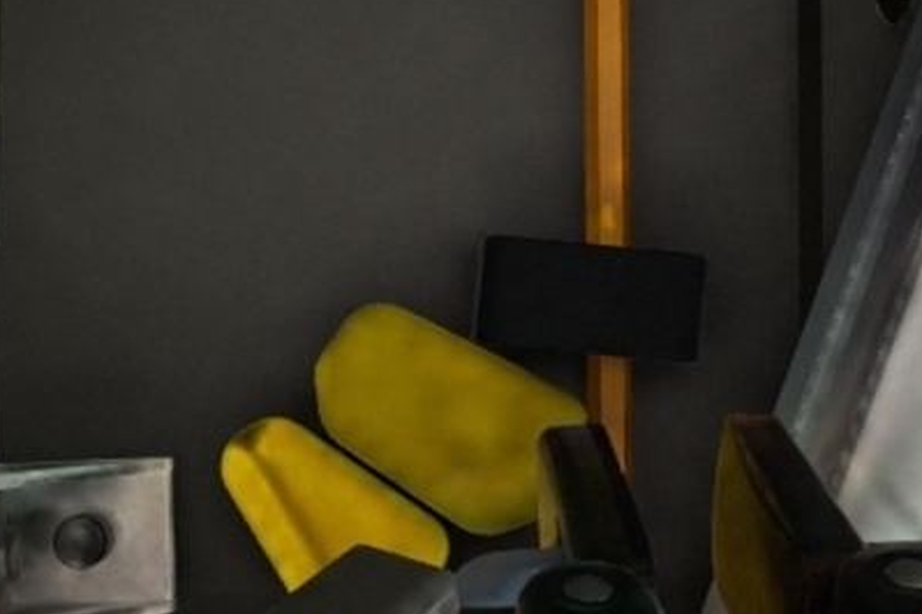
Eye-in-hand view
The remaining forward travel before the fingers are even with the spot at (391, 384) is 2.3 in.
To center the black block at pixel (588, 317) on the tool axis, the gripper moves 0.0 in to the left and 0.1 in up.
The sideways correction needed to align the end effector with the spot at (100, 379) is 3.2 in to the left.
In the gripper's camera frame, the direction toward the pencil at pixel (606, 33) is up.
To line the gripper up with the spot at (33, 552) in its own frame, it must move 1.5 in down.
Along the tool axis, the black block at pixel (588, 317) sits beyond the tool tip by 2.5 in.
The forward offset of the pencil at pixel (606, 33) from the gripper's fingertips along the tool axis is 3.4 in.
